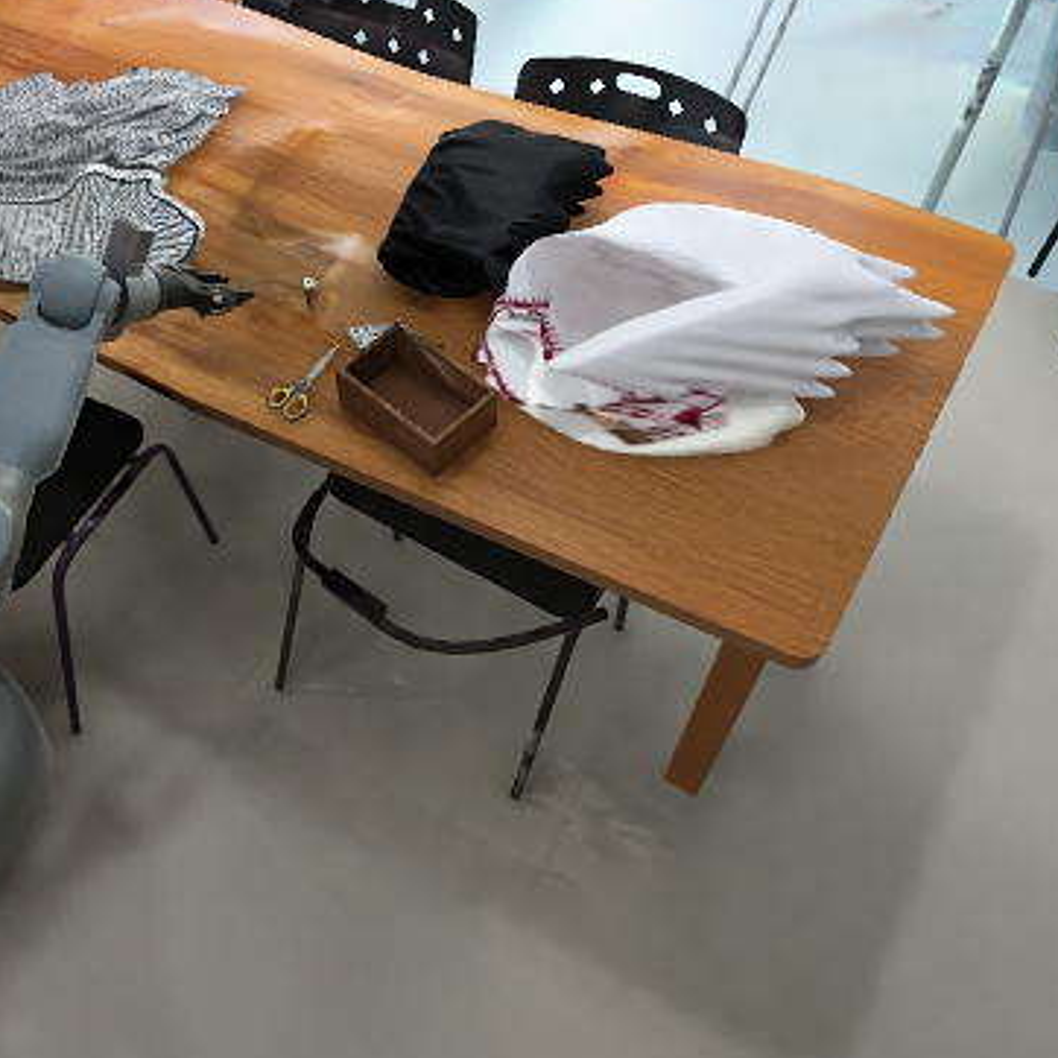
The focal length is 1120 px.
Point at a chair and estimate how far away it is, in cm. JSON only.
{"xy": [83, 483], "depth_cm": 198.5}
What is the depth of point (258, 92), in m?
2.176
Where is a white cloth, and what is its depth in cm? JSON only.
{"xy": [632, 337], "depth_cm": 156.7}
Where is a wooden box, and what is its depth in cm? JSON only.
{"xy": [396, 396], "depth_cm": 169.1}
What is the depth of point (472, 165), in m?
1.809
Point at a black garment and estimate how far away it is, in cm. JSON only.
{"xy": [515, 185], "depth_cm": 180.3}
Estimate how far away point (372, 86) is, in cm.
218.0
